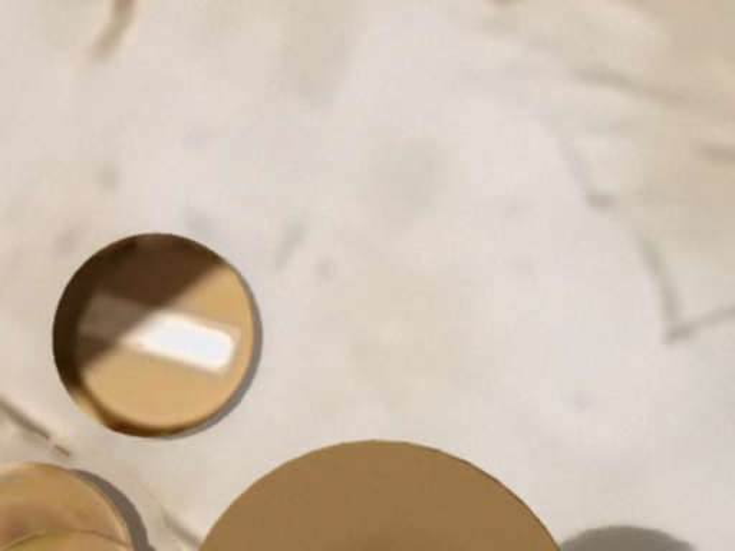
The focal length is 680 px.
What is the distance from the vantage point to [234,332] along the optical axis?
183mm

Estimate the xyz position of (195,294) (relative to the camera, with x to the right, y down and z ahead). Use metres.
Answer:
(-0.046, 0.005, 0.184)

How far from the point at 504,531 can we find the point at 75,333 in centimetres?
13.8

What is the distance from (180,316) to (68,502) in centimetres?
5.5

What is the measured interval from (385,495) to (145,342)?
4.43 inches

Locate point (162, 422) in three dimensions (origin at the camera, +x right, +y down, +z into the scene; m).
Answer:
(-0.054, 0.039, 0.181)

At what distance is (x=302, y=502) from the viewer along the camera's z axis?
0.299ft

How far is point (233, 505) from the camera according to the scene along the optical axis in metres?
0.09

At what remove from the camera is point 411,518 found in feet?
0.29

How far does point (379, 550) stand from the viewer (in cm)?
8.9

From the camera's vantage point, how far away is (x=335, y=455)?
0.300 ft

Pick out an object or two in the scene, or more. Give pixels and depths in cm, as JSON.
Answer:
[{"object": "shiny disk", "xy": [167, 358], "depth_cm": 18.3}]

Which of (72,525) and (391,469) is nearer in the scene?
(391,469)

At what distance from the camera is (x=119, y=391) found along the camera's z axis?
18.3 centimetres

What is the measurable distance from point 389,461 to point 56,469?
4.76 inches

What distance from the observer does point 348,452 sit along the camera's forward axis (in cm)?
9.1
